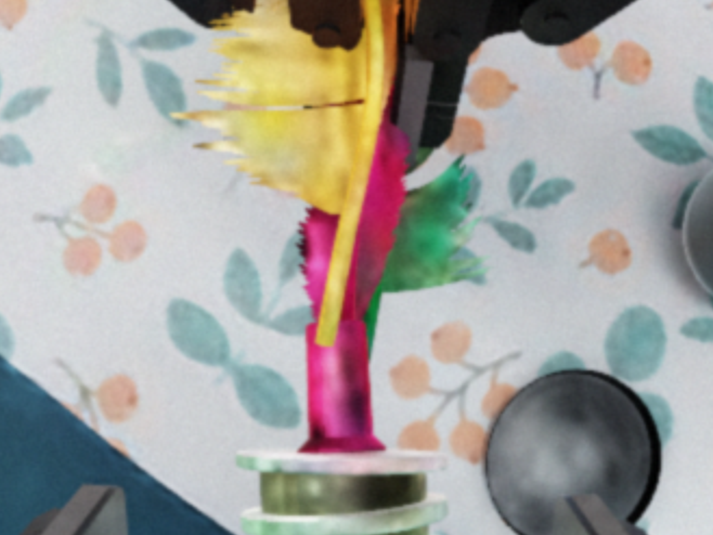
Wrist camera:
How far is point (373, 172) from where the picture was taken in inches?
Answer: 6.1
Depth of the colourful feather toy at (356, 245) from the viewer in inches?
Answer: 6.0
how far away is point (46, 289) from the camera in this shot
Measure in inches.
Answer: 14.8
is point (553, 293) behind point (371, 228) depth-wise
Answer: yes
